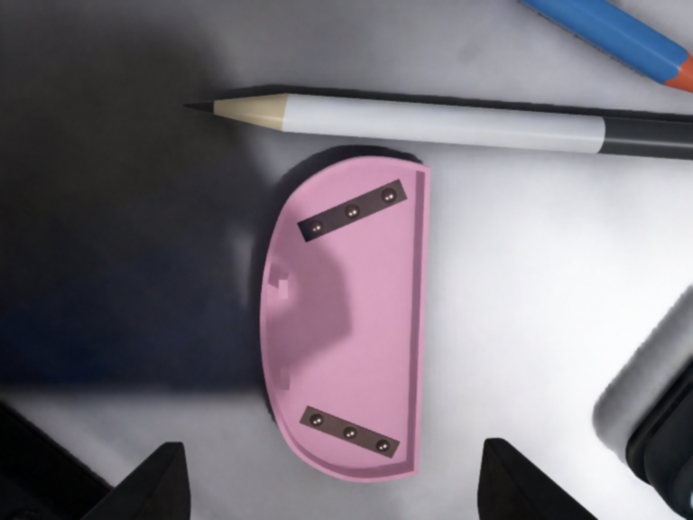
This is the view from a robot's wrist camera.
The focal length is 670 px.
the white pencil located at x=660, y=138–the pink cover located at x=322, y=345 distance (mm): 79
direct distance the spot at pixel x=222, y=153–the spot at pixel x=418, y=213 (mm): 41
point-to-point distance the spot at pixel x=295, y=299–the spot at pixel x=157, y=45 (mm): 57
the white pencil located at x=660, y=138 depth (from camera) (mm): 130
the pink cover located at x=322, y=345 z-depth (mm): 144
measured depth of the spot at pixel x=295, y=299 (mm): 141
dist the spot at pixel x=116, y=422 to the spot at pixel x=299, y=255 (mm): 57
